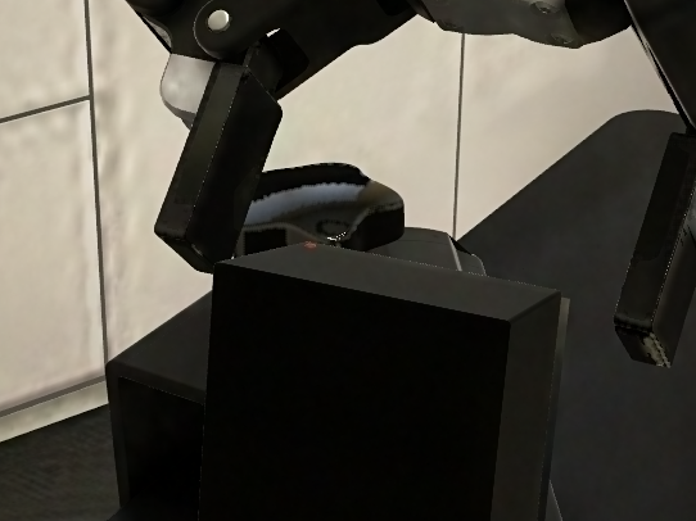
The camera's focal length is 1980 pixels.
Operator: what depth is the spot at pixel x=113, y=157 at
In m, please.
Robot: around 1.98 m
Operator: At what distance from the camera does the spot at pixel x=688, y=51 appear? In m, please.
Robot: around 0.35 m
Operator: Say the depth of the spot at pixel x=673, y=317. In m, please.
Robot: around 0.35 m
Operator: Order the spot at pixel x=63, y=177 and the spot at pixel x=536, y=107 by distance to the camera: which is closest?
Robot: the spot at pixel x=63, y=177
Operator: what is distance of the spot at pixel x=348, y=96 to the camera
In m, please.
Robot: around 2.13 m
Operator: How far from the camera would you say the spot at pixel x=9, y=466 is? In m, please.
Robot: around 2.01 m
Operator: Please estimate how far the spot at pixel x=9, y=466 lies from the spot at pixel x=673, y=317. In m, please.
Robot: around 1.72 m
